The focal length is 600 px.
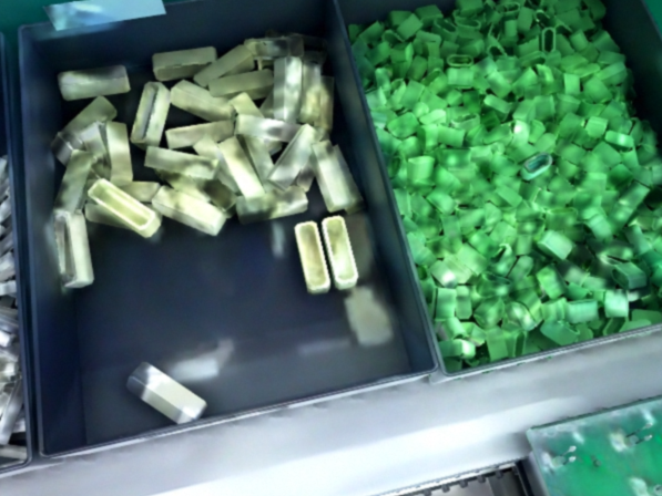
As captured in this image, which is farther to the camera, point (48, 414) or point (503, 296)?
point (503, 296)

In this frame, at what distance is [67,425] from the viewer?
0.843 ft

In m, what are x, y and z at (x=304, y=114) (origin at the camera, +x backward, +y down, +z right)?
(-0.314, -0.070, -0.014)

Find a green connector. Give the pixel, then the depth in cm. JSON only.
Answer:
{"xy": [609, 138], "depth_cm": 31.2}

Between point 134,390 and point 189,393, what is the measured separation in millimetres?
24

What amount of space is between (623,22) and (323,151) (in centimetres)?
18.7

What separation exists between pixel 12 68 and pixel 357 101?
17.6cm

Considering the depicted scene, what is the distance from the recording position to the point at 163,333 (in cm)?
29.0

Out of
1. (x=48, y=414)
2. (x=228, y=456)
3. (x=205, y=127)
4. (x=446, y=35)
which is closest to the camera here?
(x=48, y=414)

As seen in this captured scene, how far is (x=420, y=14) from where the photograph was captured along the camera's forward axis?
13.47 inches

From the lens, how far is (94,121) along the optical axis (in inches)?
12.44

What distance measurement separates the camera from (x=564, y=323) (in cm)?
27.6

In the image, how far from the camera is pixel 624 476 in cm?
24.5

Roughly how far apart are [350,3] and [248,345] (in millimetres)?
195

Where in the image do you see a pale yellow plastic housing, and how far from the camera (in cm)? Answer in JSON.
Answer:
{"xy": [337, 229], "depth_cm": 30.7}

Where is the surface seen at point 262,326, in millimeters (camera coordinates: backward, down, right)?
(-292, 38, -34)

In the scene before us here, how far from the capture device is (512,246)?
291mm

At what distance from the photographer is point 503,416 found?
0.277m

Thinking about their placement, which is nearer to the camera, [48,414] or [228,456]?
[48,414]
